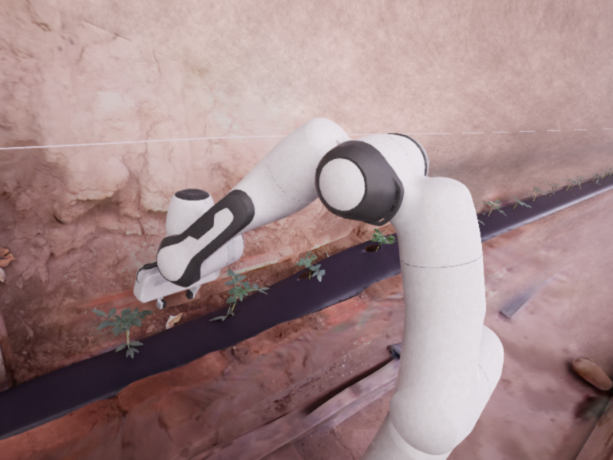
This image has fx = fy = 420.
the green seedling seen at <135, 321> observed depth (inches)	34.3
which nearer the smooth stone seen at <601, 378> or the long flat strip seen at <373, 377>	long flat strip
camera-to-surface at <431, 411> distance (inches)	20.3
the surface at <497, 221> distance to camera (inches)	83.3
